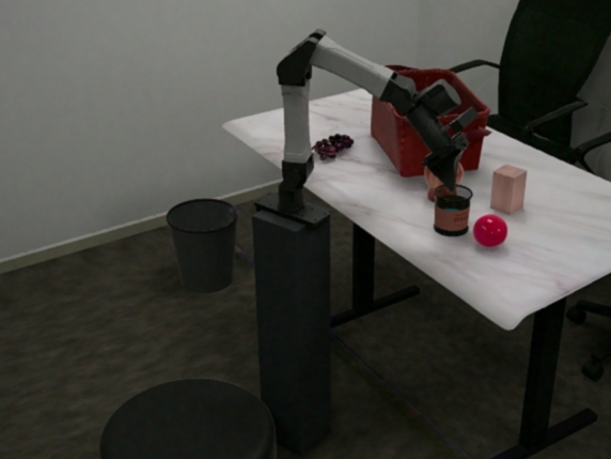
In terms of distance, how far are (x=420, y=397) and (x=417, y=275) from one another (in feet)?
2.308

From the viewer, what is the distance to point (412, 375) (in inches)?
113.94

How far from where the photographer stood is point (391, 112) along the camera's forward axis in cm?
246.2

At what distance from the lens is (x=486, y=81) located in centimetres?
378.9

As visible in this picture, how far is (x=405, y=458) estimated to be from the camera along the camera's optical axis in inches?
101.11

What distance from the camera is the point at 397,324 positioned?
313.6cm

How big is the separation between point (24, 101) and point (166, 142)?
0.592 metres

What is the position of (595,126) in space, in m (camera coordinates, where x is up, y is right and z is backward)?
(0.374, 1.058, -3.356)

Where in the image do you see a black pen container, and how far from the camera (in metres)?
(445, 216), 2.175 metres

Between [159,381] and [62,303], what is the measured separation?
0.606 m

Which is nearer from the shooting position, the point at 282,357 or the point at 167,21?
the point at 282,357

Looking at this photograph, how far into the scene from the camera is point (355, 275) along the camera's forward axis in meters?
3.100

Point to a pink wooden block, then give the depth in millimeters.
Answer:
(514, 181), 2244 millimeters

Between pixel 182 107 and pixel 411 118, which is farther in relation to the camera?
pixel 182 107

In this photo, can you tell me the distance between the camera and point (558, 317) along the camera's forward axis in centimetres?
236.4

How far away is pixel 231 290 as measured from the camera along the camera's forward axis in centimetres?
334.1

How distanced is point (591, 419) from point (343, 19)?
1.975 metres

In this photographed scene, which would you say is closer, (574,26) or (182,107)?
(574,26)

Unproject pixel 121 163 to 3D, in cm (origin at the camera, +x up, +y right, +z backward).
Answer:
(25.5, -70.9, -356.4)
